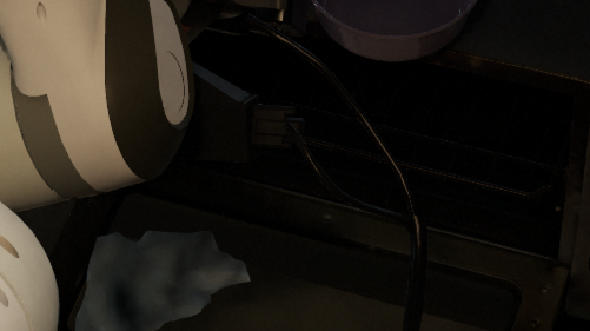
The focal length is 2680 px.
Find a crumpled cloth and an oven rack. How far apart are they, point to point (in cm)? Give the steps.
Crumpled cloth: pixel (158, 278), depth ≈ 181.2 cm
Oven rack: pixel (542, 190), depth ≈ 177.9 cm
Difference in the image plane ≈ 26.3 cm
Depth difference = 181.2 - 177.9 = 3.3 cm
Total distance = √(difference in the image plane² + depth difference²) = √(26.3² + 3.3²) = 26.5 cm
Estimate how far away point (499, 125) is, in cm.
194.5
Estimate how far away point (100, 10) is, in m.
1.368
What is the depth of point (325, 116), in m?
1.936
